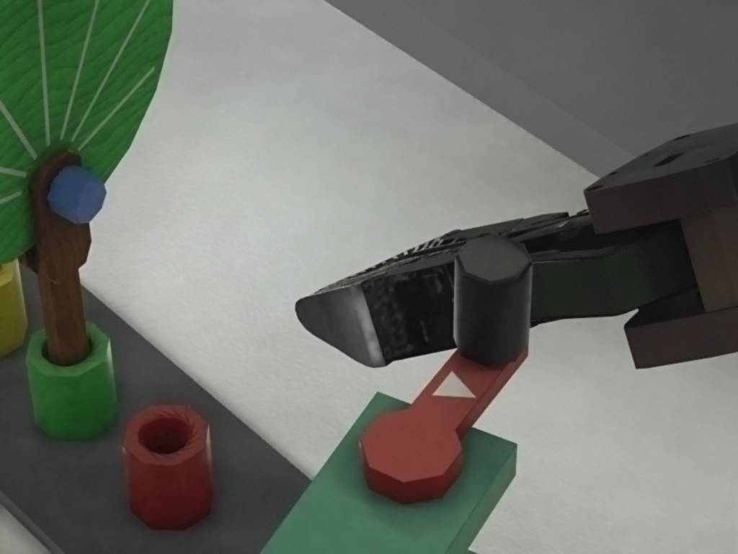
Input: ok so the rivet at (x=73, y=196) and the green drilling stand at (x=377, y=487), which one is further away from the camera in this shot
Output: The rivet.
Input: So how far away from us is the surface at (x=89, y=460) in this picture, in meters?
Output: About 0.931 m.
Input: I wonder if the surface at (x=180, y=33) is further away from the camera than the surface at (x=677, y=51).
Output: No.
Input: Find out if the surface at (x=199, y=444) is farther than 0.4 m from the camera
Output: Yes.
